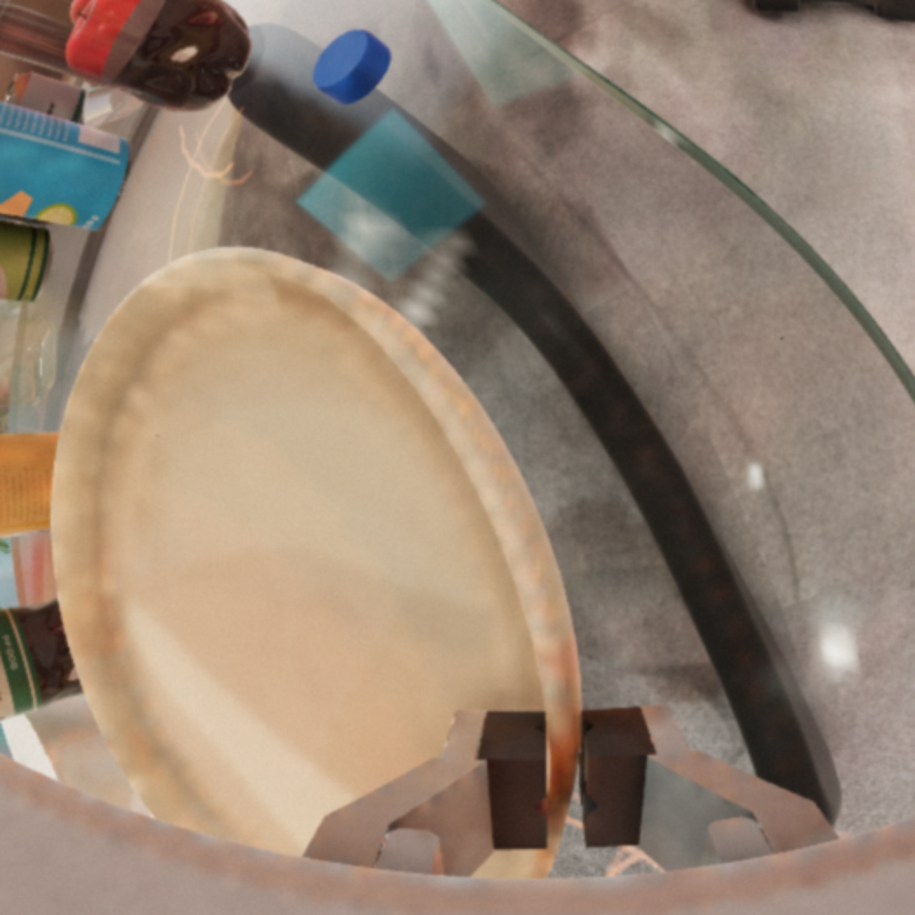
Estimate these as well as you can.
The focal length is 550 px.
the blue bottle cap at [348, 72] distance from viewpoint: 15 cm
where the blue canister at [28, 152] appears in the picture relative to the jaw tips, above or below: Above
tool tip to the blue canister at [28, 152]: 39 cm
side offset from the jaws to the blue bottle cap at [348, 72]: Left by 7 cm
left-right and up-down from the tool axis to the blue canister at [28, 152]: Left by 30 cm, up by 22 cm
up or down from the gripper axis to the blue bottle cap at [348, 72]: Up
